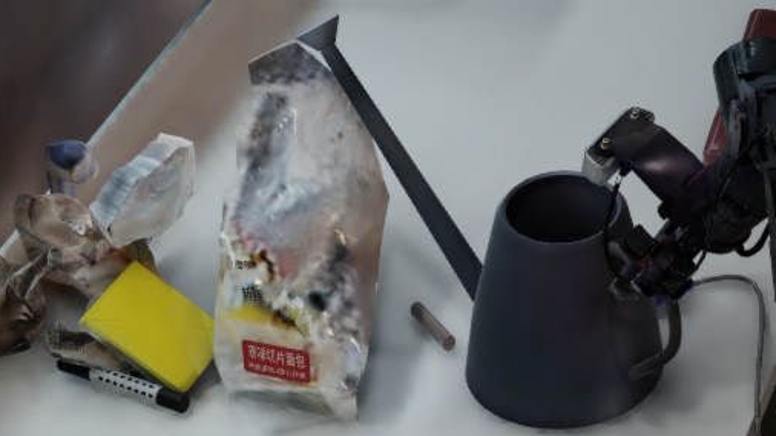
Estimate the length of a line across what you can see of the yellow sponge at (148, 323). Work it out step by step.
Real size ≈ 10.5 cm
Opposite edges: (105, 291), (205, 366)
Size in pixels = √((205 - 105)² + (366 - 291)²) = 125 px
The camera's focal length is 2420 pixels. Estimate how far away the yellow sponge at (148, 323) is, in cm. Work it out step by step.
Distance from the camera = focal length · real size / size in pixels = 2420 · 10.5 / 125 = 203.3 cm
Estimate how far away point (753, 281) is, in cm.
207.7
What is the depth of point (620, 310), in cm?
192.5
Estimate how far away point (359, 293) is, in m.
1.998
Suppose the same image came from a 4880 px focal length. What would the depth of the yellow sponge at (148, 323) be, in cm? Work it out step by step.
Distance from the camera = focal length · real size / size in pixels = 4880 · 10.5 / 125 = 409.9 cm
